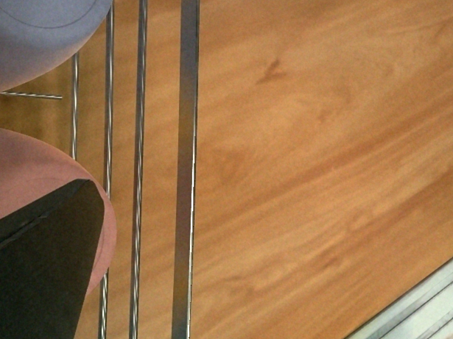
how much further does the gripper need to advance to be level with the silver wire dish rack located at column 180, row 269 5.0cm
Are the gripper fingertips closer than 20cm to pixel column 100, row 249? yes
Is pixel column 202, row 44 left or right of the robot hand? left
